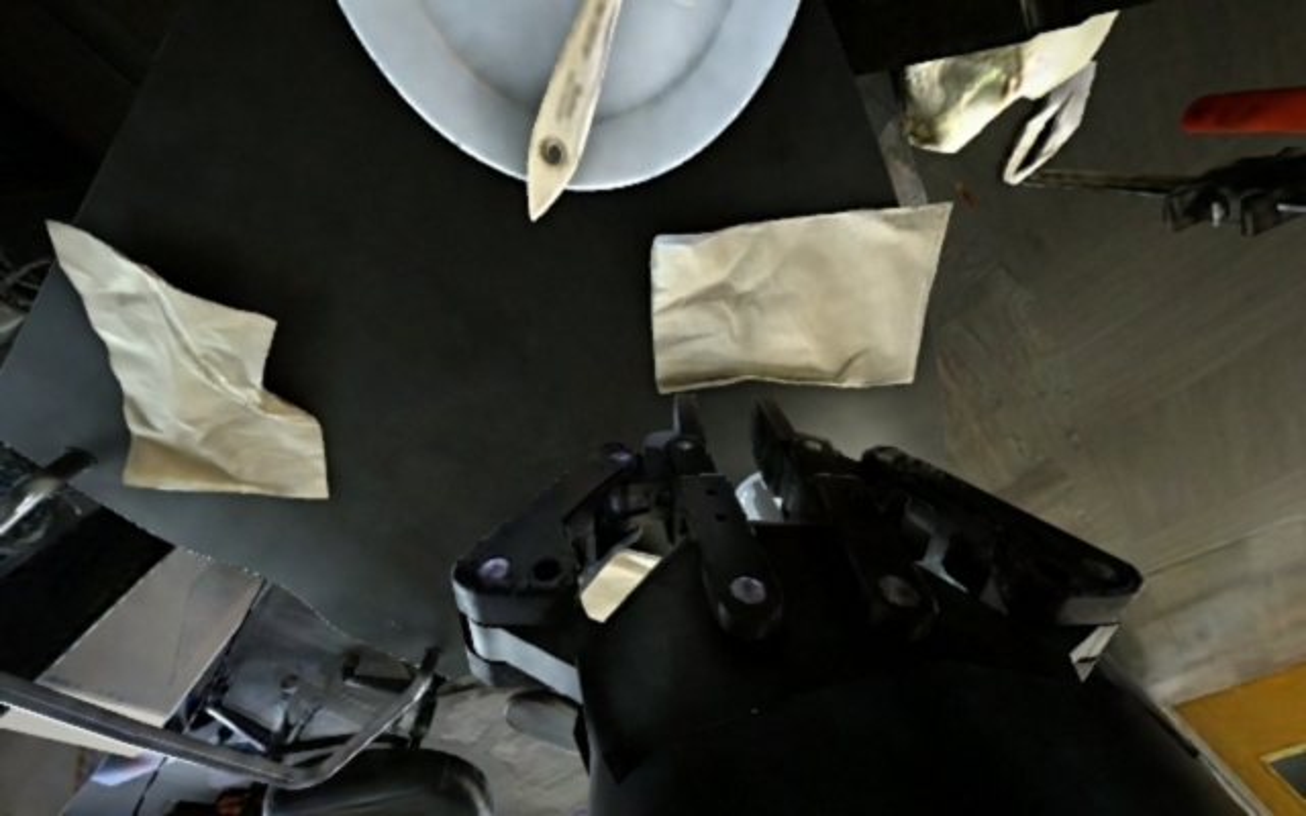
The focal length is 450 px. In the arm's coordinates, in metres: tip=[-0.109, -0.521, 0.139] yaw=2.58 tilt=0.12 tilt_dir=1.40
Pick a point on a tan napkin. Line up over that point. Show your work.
Tan napkin: pixel (766, 280)
Spot straight below the gripper: (687, 322)
Offset right in the picture ~ 0.043 m
Offset up in the picture ~ 0.024 m
Picture right, in the arm's axes = (cos(yaw), sin(yaw)) = (cos(2.58), sin(2.58)) = (-0.846, 0.533)
Picture up, in the arm's axes = (-sin(yaw), cos(yaw)) = (-0.533, -0.846)
Move = offset right * picture right + offset up * picture up = 0.043 * (-0.846, 0.533) + 0.024 * (-0.533, -0.846) = (-0.049, 0.003) m
Goal = tip + move = (-0.109, -0.521) + (-0.049, 0.003) = (-0.158, -0.518) m
Distance to move = sqrt((-0.049)**2 + 0.003**2) = 0.049 m
Lined up to begin with (within 0.02 m)? 0.049 >= 0.02, so no
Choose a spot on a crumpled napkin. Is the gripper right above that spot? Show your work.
Crumpled napkin: pixel (256, 443)
Spot straight below the gripper: (687, 322)
Offset right in the picture ~ -0.271 m
Offset up in the picture ~ -0.081 m
Picture right, in the arm's axes = (cos(yaw), sin(yaw)) = (cos(2.58), sin(2.58)) = (-0.846, 0.533)
Picture up, in the arm's axes = (-sin(yaw), cos(yaw)) = (-0.533, -0.846)
Move = offset right * picture right + offset up * picture up = -0.271 * (-0.846, 0.533) + (-0.081) * (-0.533, -0.846) = (0.272, -0.076) m
Goal = tip + move = (-0.109, -0.521) + (0.272, -0.076) = (0.163, -0.597) m
Distance to move = sqrt(0.272**2 + (-0.076)**2) = 0.282 m
Lined up (within 0.02 m)? 0.282 >= 0.02, so no
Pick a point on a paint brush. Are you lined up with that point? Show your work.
Paint brush: pixel (566, 92)
Spot straight below the gripper: (687, 322)
Offset right in the picture ~ -0.059 m
Offset up in the picture ~ 0.107 m
Picture right, in the arm's axes = (cos(yaw), sin(yaw)) = (cos(2.58), sin(2.58)) = (-0.846, 0.533)
Picture up, in the arm's axes = (-sin(yaw), cos(yaw)) = (-0.533, -0.846)
Move = offset right * picture right + offset up * picture up = -0.059 * (-0.846, 0.533) + 0.107 * (-0.533, -0.846) = (-0.007, -0.122) m
Goal = tip + move = (-0.109, -0.521) + (-0.007, -0.122) = (-0.116, -0.643) m
Distance to move = sqrt((-0.007)**2 + (-0.122)**2) = 0.122 m
Lined up (within 0.02 m)? 0.122 >= 0.02, so no
